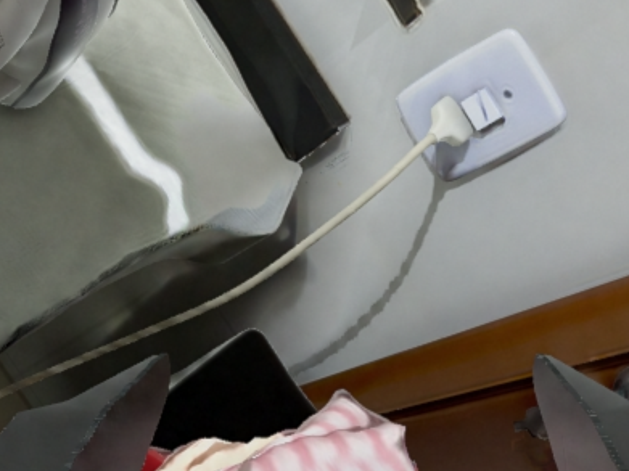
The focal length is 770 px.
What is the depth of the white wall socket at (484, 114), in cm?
55.5
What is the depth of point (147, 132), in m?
0.596
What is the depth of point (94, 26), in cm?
45.0
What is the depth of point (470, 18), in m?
0.538
